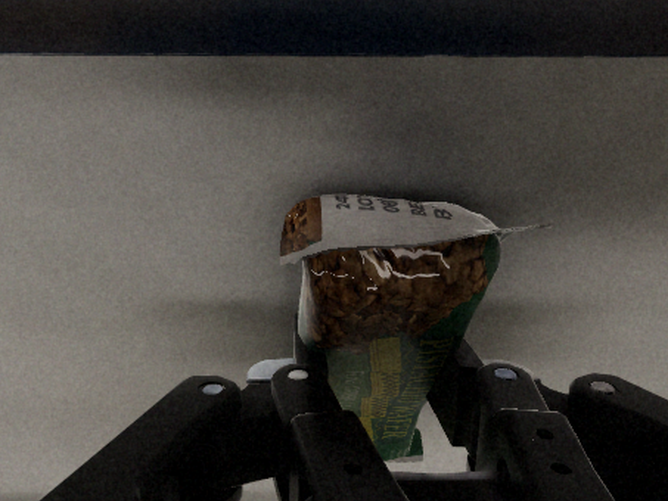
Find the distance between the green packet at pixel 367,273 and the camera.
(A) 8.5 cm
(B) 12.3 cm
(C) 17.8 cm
B
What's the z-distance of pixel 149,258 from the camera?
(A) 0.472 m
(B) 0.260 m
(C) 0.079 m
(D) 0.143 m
D
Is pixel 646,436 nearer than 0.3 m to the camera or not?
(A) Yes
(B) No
A
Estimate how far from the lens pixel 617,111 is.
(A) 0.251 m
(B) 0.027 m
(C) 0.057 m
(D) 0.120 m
D
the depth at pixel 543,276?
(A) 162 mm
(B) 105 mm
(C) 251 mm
A
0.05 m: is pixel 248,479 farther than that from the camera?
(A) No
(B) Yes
B
